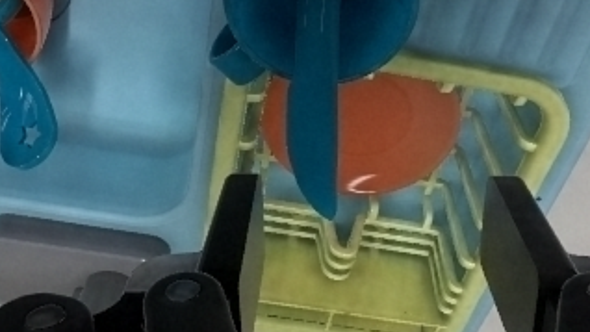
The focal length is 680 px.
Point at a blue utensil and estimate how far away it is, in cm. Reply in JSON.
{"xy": [321, 112], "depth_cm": 21.4}
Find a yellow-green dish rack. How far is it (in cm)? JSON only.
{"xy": [342, 282], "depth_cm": 36.1}
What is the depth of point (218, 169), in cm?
28.9
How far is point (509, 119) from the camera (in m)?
0.299
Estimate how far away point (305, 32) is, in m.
0.215
